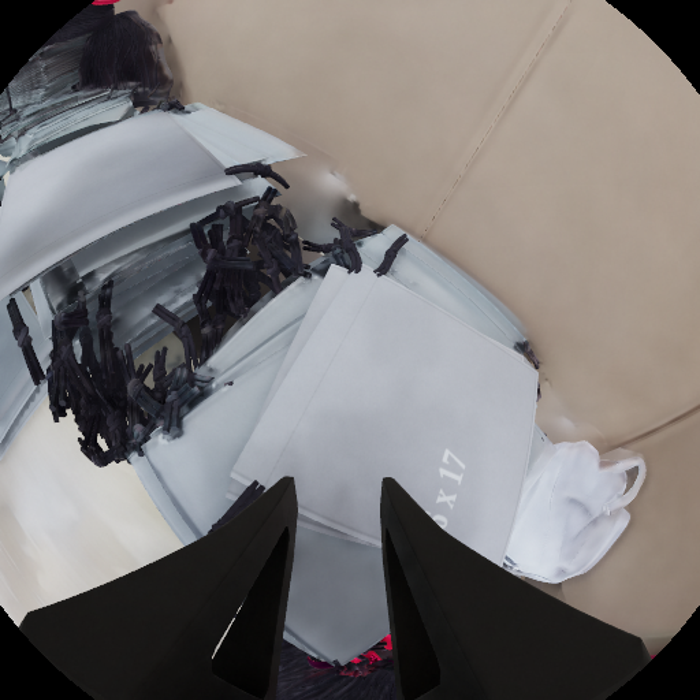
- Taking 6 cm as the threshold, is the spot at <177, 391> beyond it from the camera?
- Yes
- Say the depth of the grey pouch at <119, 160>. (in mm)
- 130 mm
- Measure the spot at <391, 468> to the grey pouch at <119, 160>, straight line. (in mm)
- 261 mm
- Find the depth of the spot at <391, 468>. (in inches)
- 5.8 in
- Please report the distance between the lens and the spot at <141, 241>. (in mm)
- 137 mm
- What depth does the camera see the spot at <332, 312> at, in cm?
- 17.9 cm
